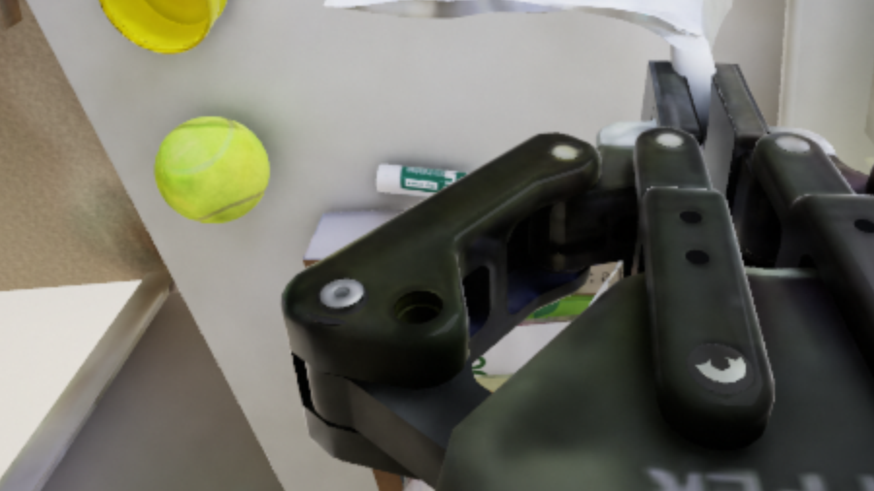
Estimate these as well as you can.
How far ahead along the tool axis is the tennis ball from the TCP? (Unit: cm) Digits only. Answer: 18.8
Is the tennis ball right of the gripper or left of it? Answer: left
